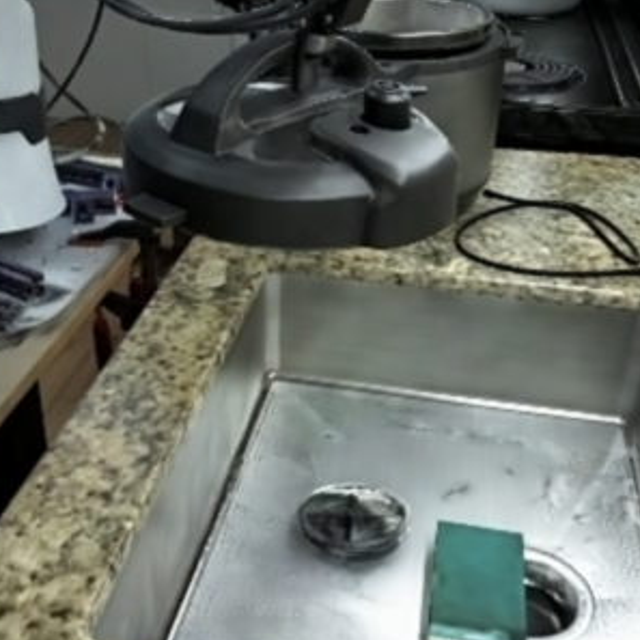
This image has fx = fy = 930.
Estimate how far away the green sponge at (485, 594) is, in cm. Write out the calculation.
True span ≈ 7.3 cm
Edges: (431, 590), (525, 598)
Apparent span = √((525 − 431)² + (598 − 590)²) = 94 px
Depth = focal length × true span ÷ apparent span = 930 × 7.3 ÷ 94 = 72.2 cm
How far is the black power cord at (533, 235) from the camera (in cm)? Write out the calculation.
True span ≈ 18.3 cm
Edges: (461, 224), (639, 253)
Apparent span = √((639 − 461)² + (253 − 224)²) = 180 px
Depth = focal length × true span ÷ apparent span = 930 × 18.3 ÷ 180 = 94.5 cm
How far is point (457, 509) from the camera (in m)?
0.860
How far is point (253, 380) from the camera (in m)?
0.966
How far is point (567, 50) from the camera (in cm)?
145.7
